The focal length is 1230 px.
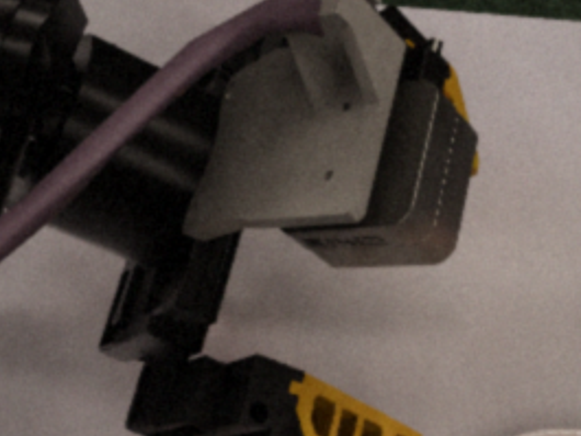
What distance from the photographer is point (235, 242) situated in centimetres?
34.8

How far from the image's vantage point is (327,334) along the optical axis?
475 mm

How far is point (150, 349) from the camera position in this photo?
0.362 m

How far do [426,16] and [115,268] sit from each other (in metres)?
0.183

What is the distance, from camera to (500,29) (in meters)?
0.548

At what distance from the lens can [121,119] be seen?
0.251 meters

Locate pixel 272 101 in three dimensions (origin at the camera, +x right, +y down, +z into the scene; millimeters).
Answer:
(-5, -31, 326)

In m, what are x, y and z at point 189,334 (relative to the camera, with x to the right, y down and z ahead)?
(-0.029, 0.033, 0.357)

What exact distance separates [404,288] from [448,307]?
19 mm

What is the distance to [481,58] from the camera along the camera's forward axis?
53.9 centimetres

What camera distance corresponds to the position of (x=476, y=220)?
505mm

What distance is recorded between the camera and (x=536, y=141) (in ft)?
1.725

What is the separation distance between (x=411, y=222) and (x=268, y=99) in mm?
59

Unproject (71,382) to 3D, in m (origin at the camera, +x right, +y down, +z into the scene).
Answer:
(-0.080, 0.060, 0.451)

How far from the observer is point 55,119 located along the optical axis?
0.341 meters

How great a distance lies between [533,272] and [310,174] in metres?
0.218
